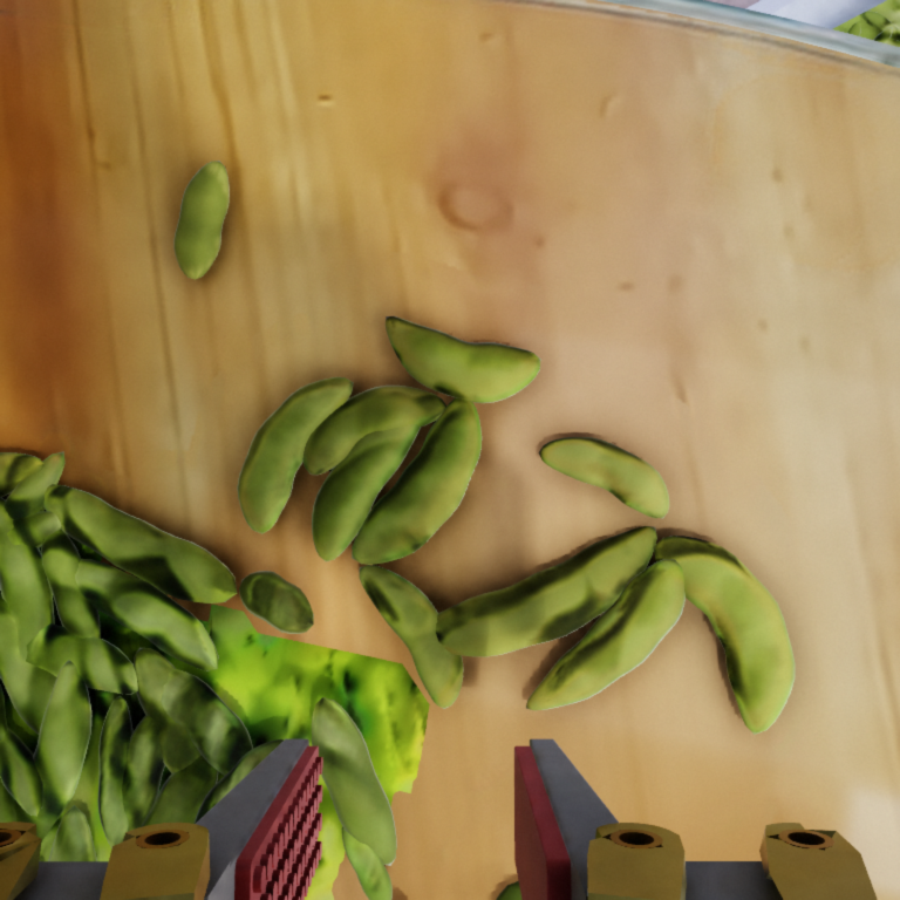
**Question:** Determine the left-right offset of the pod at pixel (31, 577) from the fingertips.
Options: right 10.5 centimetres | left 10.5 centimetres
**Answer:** left 10.5 centimetres

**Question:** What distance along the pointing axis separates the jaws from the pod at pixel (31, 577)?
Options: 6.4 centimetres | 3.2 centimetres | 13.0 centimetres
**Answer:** 6.4 centimetres

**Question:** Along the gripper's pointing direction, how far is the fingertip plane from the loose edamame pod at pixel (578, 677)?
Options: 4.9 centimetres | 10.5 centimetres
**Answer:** 4.9 centimetres

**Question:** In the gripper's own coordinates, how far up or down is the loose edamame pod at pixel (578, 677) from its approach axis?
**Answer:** up 1.4 centimetres

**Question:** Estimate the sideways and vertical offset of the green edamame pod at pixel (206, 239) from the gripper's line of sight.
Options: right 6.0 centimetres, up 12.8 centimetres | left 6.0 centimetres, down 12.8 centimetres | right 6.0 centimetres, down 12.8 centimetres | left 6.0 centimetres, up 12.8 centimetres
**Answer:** left 6.0 centimetres, up 12.8 centimetres

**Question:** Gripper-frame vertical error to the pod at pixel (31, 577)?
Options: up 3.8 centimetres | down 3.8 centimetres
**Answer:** up 3.8 centimetres

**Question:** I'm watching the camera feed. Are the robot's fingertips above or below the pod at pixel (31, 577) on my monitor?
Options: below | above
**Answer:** below

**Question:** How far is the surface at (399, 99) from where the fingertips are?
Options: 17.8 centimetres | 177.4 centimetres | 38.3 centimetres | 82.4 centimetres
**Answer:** 17.8 centimetres

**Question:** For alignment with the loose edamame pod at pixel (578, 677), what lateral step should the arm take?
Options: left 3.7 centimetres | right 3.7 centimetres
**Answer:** right 3.7 centimetres

